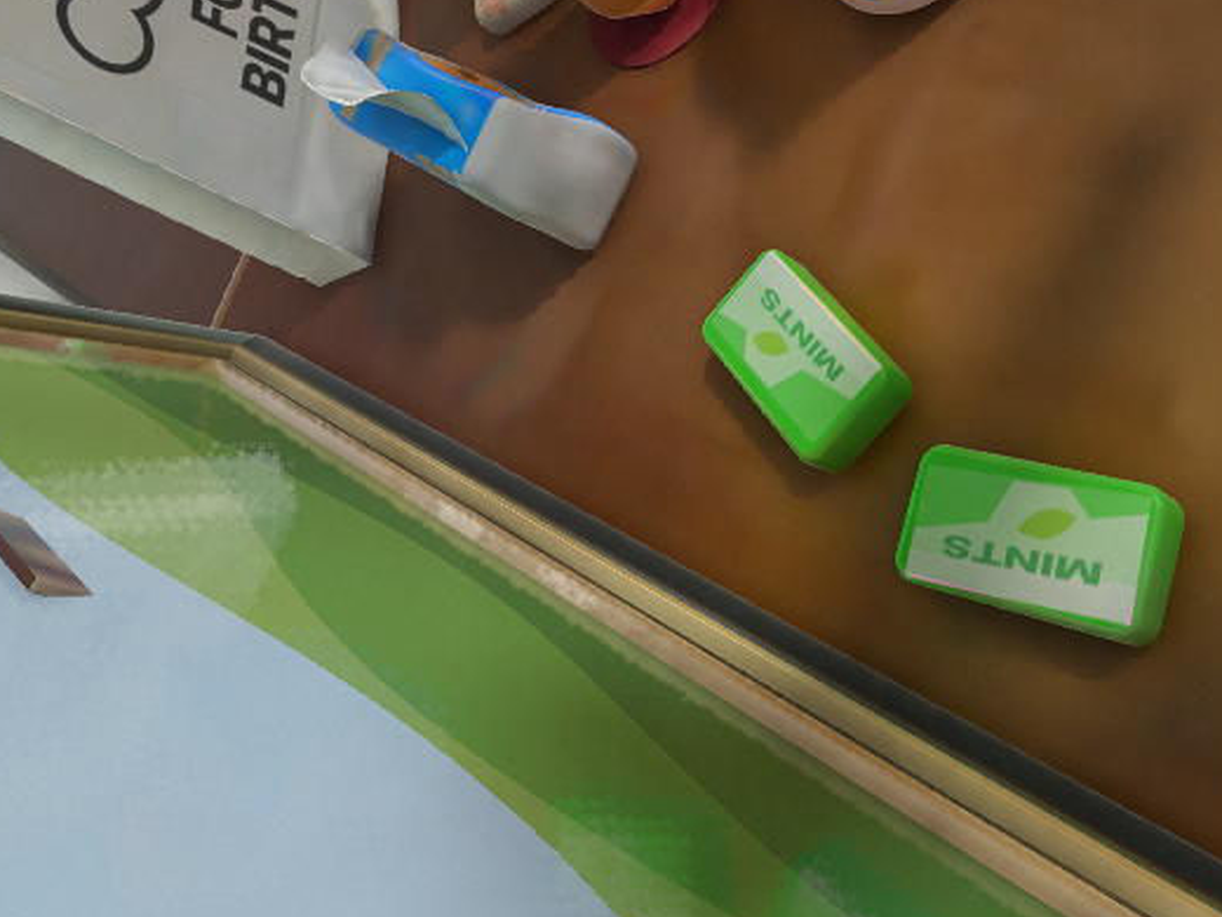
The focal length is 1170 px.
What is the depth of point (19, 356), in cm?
52.9
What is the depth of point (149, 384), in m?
0.55
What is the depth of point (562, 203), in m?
0.51
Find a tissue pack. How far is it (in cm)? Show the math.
Location: (539, 172)
Opposite edges: (314, 54), (620, 200)
Apparent size = √((620 − 314)² + (200 − 54)²) = 339 px
Real size ≈ 15.1 cm
Depth = focal length × real size / apparent size = 1170 × 15.1 / 339 = 52.1 cm
